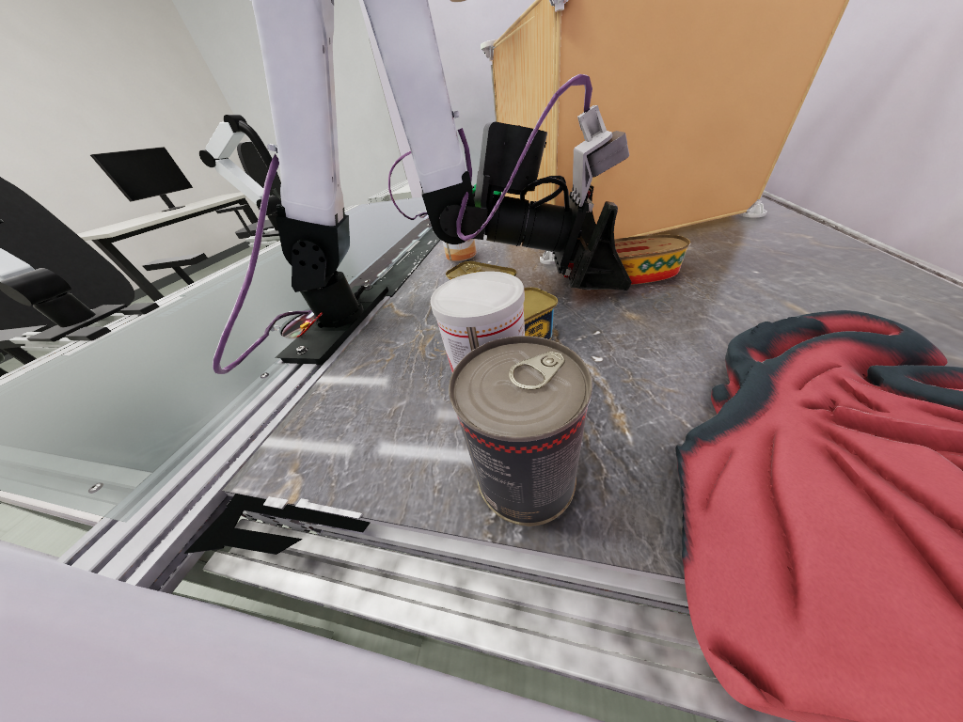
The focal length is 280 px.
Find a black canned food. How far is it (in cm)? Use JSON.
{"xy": [492, 385], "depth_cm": 15.1}
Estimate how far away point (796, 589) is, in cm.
12.9
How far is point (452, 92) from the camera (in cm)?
92.4
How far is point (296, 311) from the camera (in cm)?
46.4
